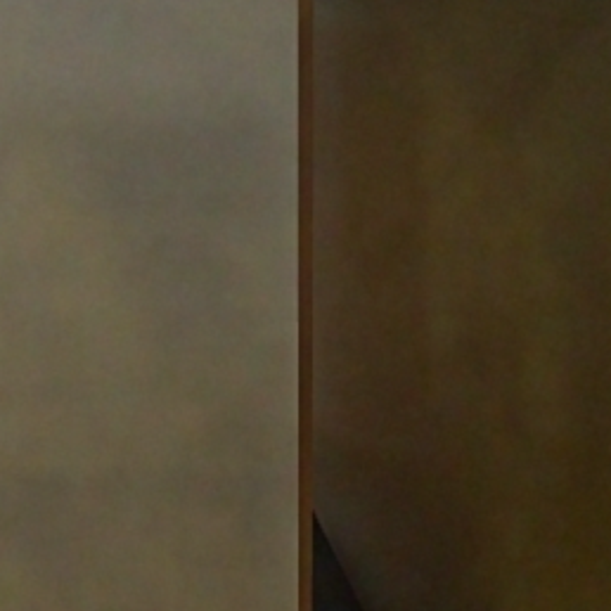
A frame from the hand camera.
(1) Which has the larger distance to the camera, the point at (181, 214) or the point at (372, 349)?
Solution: point at (372, 349)
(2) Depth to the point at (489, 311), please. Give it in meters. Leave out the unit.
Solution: 0.123
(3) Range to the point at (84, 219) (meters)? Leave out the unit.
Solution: 0.066
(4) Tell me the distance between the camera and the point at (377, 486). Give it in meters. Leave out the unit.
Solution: 0.185
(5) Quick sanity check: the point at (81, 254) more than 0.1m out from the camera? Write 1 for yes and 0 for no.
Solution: 0
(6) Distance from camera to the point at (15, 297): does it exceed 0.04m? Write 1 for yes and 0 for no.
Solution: 1
